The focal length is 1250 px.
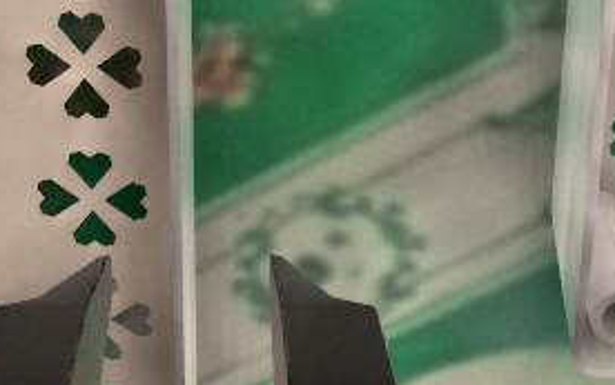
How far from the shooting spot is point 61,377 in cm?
14.3

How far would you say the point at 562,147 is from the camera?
21.2cm

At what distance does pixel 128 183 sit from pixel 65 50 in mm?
27

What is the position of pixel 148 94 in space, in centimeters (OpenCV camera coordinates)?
(-2.7, -1.7, 21.3)

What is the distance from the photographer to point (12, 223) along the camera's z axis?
22.7 cm

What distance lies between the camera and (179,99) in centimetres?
17.6

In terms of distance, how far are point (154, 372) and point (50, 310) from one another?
3.41 inches

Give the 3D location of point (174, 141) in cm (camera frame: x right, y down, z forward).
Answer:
(-1.9, -0.7, 17.8)

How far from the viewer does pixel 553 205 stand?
0.735 ft

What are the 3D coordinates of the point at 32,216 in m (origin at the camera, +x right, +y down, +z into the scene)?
(-0.050, 0.004, 0.226)

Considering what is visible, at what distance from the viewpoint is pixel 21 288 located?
0.234 metres

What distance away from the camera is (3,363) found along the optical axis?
14.6 cm

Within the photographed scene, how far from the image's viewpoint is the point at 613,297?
0.639 ft

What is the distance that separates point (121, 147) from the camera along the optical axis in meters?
0.219

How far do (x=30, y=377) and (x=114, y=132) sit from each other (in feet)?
0.265
